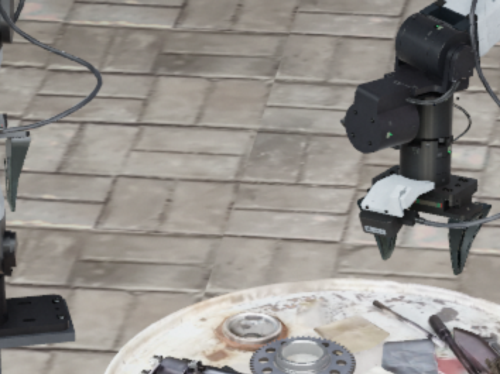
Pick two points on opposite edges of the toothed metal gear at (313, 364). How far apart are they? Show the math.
Actual span ≈ 11.9 cm
Endpoints: (250, 364), (355, 364)
Span in the image = 355 − 250 = 105 px
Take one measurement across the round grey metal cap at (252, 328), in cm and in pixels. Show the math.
Actual span ≈ 6.5 cm
Endpoints: (223, 328), (280, 328)
Span in the image = 280 − 223 = 57 px
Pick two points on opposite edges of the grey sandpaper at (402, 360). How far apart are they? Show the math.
Actual span ≈ 6.3 cm
Endpoints: (381, 362), (436, 358)
Span in the image = √((436 − 381)² + (362 − 358)²) = 55 px
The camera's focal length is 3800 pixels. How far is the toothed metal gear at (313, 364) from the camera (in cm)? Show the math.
Distance = focal length × actual span / span in the image = 3800 × 11.9 / 105 = 430.7 cm
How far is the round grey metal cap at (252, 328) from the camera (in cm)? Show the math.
Distance = focal length × actual span / span in the image = 3800 × 6.5 / 57 = 433.3 cm
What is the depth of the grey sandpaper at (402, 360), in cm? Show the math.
Distance = focal length × actual span / span in the image = 3800 × 6.3 / 55 = 435.3 cm
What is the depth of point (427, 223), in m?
4.093
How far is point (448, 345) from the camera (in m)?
4.318
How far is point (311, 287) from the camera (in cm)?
444.0
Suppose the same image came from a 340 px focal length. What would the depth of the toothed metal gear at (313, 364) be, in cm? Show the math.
Distance = focal length × actual span / span in the image = 340 × 11.9 / 105 = 38.5 cm
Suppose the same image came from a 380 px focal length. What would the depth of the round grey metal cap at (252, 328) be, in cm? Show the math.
Distance = focal length × actual span / span in the image = 380 × 6.5 / 57 = 43.3 cm
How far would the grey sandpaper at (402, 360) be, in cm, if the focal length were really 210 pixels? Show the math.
Distance = focal length × actual span / span in the image = 210 × 6.3 / 55 = 24.1 cm
